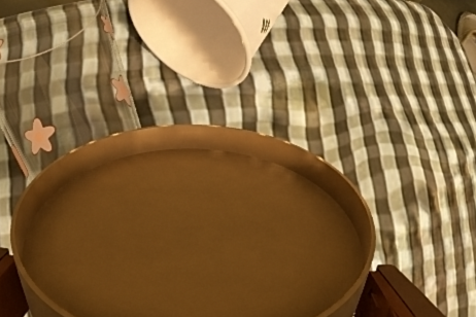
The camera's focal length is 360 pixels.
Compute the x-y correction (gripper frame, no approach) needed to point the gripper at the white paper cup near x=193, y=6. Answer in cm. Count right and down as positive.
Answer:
(-0.6, -8.5)
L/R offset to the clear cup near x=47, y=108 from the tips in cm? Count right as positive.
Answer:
-5.9
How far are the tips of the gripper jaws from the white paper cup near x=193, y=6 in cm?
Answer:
18.8
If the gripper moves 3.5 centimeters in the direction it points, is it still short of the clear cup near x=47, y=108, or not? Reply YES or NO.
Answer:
YES
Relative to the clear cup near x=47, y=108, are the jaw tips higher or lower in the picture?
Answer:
lower
